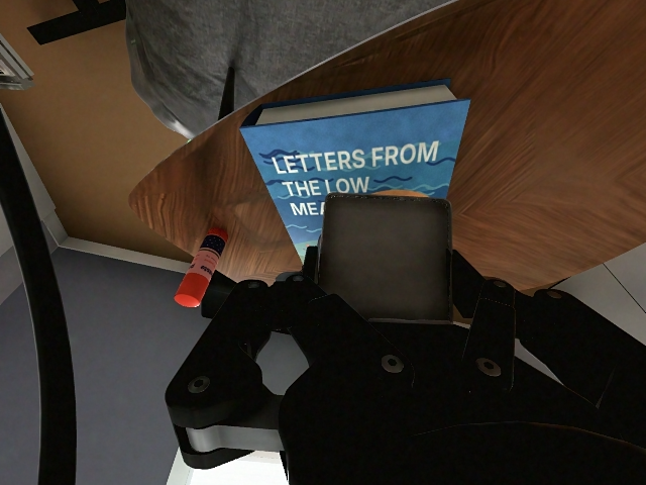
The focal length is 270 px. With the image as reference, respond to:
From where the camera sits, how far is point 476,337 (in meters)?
0.080

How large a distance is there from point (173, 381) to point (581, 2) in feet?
1.007

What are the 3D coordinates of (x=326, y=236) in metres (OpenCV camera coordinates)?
(0.002, -0.003, 0.162)

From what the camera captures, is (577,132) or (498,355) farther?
(577,132)

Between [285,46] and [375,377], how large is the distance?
2.322 feet

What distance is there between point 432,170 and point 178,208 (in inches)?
11.74

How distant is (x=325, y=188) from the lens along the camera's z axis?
244 mm

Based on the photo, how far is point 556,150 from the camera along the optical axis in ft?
0.826

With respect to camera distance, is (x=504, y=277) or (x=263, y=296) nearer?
(x=263, y=296)

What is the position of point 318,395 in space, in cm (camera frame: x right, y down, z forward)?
(-0.1, 3.9, 6.9)

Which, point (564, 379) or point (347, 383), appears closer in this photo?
point (347, 383)

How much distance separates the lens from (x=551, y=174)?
27.1 cm

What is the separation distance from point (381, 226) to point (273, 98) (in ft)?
0.521

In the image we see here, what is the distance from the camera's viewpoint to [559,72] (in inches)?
8.15

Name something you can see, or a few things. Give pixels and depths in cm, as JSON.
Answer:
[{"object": "glue stick", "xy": [214, 247], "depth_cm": 33.6}]

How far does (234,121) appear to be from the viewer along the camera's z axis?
25.2 centimetres

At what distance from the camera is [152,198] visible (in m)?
0.329

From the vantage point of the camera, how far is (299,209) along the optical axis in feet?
0.886
